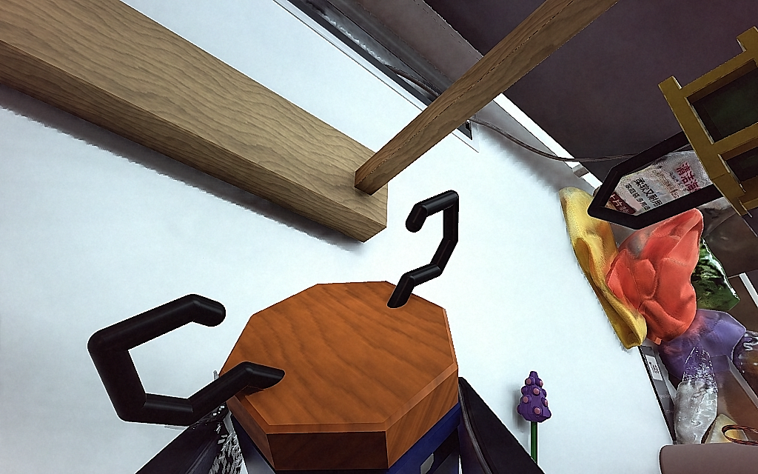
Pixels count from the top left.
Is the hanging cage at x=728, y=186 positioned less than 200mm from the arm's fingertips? yep
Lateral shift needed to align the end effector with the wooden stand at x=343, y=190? 21mm to the left
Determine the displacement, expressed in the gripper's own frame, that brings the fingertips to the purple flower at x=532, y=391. 139mm to the right, then 184mm down, then 186mm forward
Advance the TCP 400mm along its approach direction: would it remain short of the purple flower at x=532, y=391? nope
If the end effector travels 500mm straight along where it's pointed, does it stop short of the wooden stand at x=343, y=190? nope
